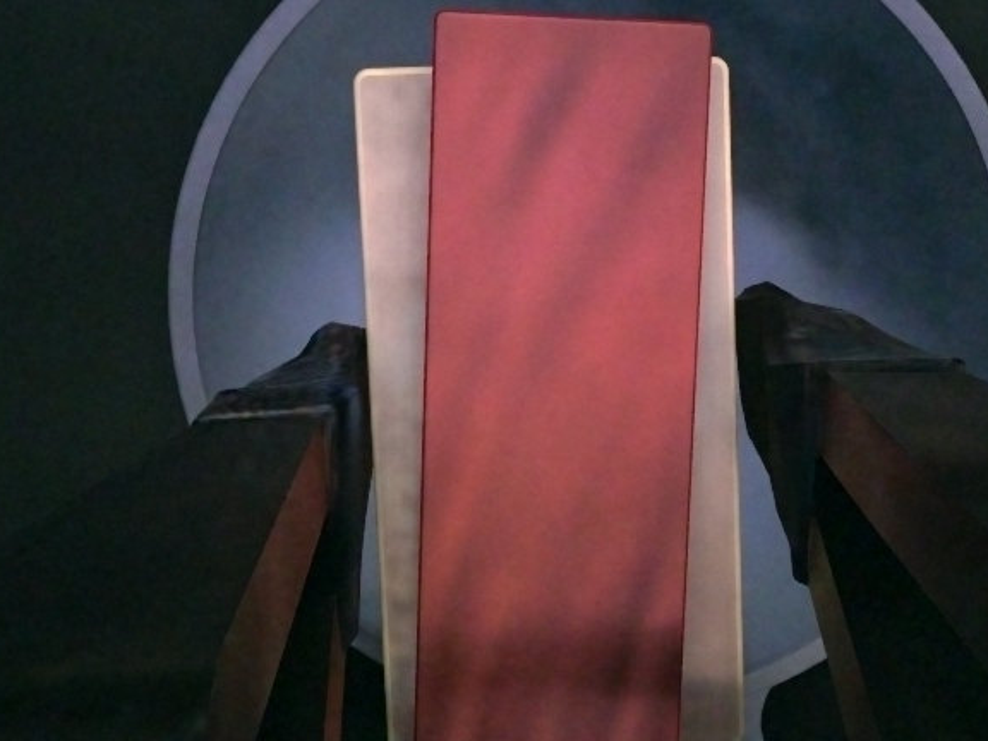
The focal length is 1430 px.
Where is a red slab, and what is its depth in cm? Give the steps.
Position in the image: (518, 572)
Opposite edges: (424, 375), (696, 382)
Span in pixels = sqrt((696 - 424)**2 + (382 - 375)**2) = 272 px
Actual span ~ 2.4 cm
Depth = focal length * actual span / span in pixels = 1430 * 2.4 / 272 = 12.6 cm
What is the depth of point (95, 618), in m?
0.081
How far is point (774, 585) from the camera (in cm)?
22.9
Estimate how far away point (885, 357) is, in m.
0.121
